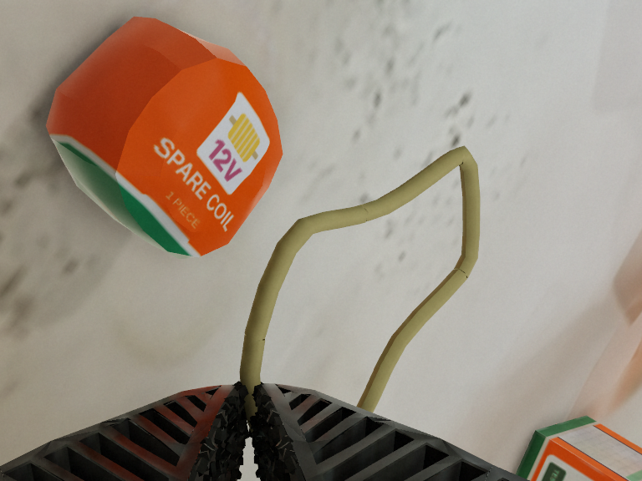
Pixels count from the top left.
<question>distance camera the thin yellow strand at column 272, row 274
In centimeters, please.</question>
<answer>8.9 centimeters.</answer>
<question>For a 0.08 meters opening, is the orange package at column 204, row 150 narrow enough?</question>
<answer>Yes.</answer>
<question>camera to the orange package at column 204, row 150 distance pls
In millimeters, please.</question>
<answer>134 millimeters.</answer>
